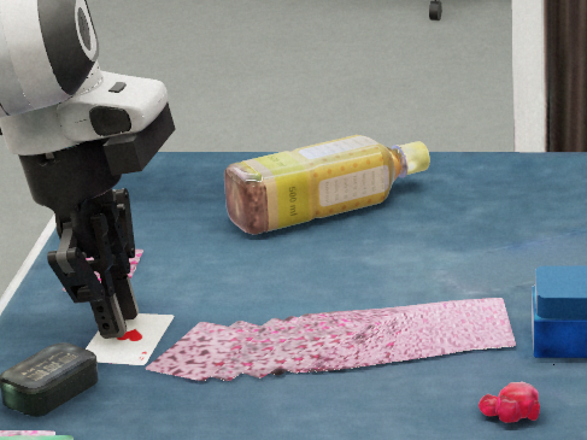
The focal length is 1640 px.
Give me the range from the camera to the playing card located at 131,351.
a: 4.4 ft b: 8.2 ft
a
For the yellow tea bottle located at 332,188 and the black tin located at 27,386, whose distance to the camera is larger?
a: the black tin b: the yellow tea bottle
b
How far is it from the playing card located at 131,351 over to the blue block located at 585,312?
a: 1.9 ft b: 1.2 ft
b
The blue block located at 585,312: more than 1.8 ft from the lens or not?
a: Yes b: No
a
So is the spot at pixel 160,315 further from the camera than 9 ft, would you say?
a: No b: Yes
a
